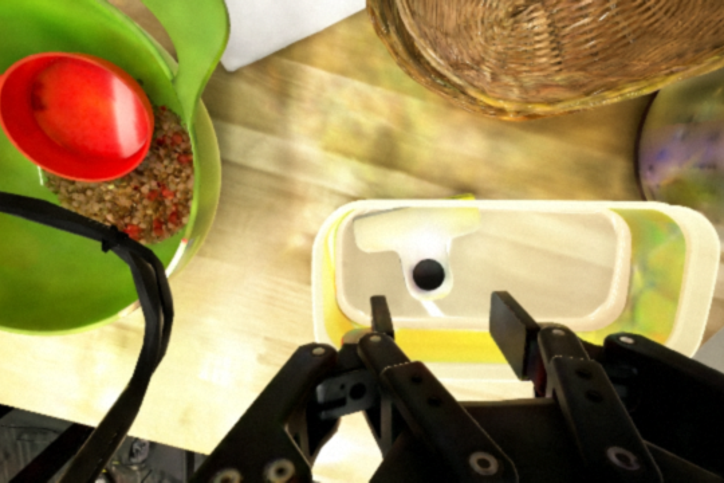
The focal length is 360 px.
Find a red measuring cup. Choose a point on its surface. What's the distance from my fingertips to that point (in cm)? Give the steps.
Where the fingertips would meet: at (437, 312), depth ≈ 16.9 cm
Red measuring cup: at (47, 93), depth ≈ 22.6 cm
Forward = object depth − fingertip depth = 22.6 − 16.9 = 5.7 cm
Right of the fingertips ≈ -23.1 cm
Down from the fingertips ≈ -12.5 cm
Straight-line distance = √(forward² + right² + down²) = √(5.7² + (-23.1)² + (-12.5)²) = 26.9 cm
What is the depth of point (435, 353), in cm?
25.2
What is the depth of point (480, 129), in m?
0.262
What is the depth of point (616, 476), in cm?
6.3
